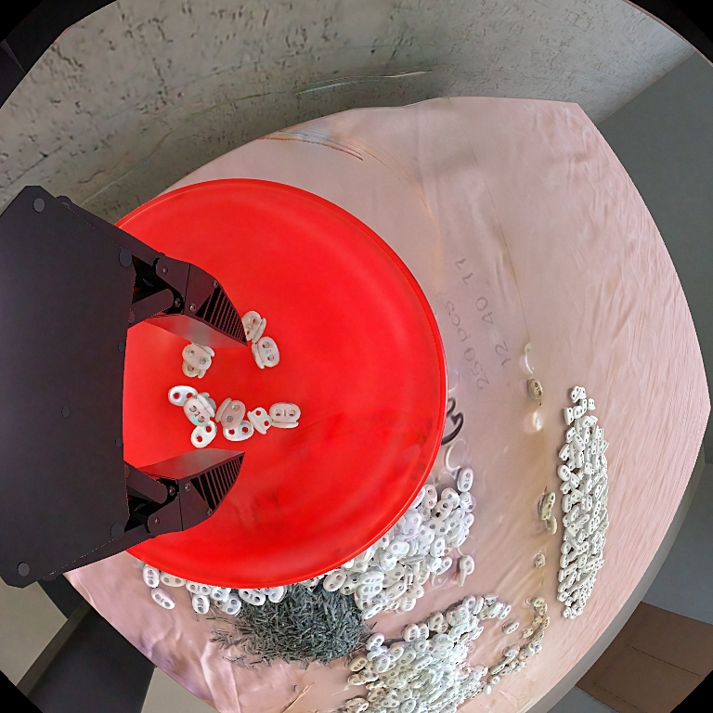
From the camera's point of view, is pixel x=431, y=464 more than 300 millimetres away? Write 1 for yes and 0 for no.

0

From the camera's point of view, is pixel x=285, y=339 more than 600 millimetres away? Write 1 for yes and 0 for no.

0

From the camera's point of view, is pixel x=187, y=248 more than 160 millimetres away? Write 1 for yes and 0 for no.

1

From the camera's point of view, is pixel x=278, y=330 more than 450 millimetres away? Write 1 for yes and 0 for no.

0

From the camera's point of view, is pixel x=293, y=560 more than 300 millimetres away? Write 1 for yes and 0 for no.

0

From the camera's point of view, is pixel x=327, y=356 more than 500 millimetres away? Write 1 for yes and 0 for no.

0

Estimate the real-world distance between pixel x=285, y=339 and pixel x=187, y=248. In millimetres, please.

102 millimetres

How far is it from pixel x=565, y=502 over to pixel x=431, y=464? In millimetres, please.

262 millimetres

